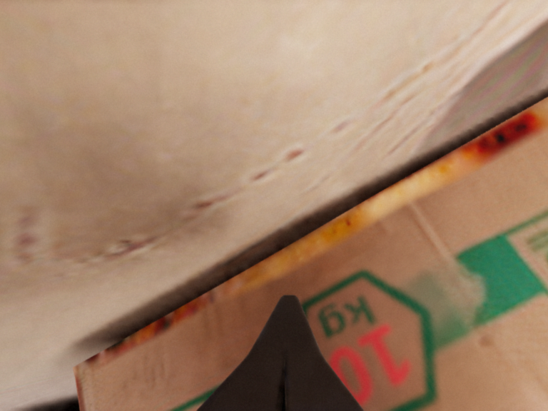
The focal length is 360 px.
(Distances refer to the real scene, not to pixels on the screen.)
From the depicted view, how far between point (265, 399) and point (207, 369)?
9.5 cm

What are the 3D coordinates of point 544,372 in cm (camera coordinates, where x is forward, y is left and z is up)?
(10.2, -8.1, -5.0)

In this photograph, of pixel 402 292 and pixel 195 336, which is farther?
pixel 195 336

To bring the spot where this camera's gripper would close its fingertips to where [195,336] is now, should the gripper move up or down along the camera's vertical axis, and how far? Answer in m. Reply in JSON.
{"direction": "down", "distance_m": 0.023}

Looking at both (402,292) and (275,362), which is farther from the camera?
(402,292)

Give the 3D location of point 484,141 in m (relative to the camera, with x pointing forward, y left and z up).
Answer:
(0.139, -0.086, 0.026)

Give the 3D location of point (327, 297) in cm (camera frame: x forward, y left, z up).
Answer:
(13.5, -2.1, -3.5)

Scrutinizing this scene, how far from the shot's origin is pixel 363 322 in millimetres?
126

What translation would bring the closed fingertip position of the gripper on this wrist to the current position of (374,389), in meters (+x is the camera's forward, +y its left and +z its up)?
(0.007, -0.028, -0.029)

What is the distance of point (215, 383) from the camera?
14.1 cm

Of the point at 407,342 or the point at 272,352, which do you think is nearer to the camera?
the point at 272,352

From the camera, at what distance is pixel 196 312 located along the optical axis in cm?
16.0

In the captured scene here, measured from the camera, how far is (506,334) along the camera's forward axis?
0.109 metres

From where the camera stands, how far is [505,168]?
0.134 metres

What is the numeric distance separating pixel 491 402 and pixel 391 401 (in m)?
0.029

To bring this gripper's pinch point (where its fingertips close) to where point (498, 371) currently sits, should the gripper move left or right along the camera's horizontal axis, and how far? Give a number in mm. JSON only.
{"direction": "right", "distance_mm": 64}

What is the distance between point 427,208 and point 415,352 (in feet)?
0.175

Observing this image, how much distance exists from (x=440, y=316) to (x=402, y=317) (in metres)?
0.013

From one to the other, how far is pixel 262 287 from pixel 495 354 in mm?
86

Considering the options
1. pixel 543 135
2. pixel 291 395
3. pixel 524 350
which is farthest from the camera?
pixel 543 135

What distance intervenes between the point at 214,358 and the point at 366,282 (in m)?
0.068

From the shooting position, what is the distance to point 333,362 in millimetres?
125

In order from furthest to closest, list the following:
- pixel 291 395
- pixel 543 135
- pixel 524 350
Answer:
pixel 543 135 > pixel 524 350 > pixel 291 395

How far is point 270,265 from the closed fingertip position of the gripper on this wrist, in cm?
4.4

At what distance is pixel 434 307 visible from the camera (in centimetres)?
11.9

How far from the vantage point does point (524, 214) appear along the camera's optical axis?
0.128m

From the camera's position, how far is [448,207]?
0.438 ft
